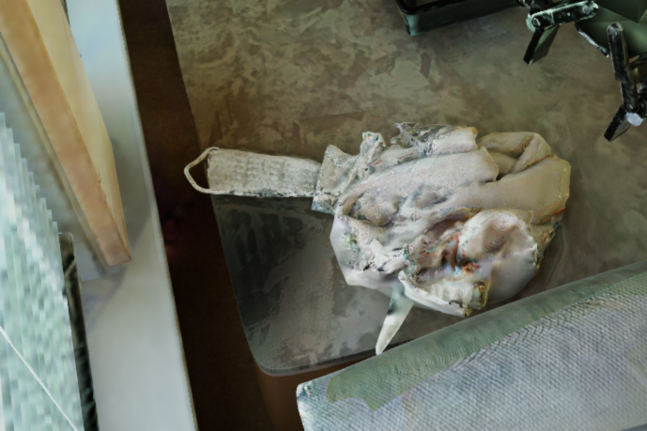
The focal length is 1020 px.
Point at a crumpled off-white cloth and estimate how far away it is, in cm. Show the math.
Location: (425, 215)
Opposite edges: (372, 132), (398, 330)
Size in pixels = √((398 - 372)² + (330 - 132)²) = 200 px
Actual size ≈ 16.5 cm
Distance = focal length · actual size / size in pixels = 1020 · 16.5 / 200 = 84.2 cm
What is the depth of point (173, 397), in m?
0.843
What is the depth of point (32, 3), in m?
0.616
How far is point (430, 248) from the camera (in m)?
0.779
